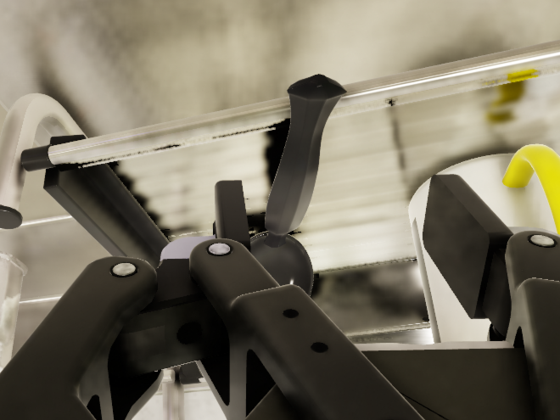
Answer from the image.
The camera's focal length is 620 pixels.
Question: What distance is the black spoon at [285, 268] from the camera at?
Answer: Approximately 40.5cm

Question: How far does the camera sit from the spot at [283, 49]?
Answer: Approximately 31.8cm

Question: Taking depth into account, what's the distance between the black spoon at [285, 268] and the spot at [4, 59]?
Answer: Approximately 21.0cm

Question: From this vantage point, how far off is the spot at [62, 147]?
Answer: Approximately 27.3cm

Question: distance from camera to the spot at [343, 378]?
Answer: Approximately 8.2cm

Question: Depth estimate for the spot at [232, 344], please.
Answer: Approximately 10.4cm

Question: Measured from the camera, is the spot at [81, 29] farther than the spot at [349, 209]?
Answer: Nope

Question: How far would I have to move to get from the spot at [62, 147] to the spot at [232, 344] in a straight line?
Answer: Approximately 19.9cm

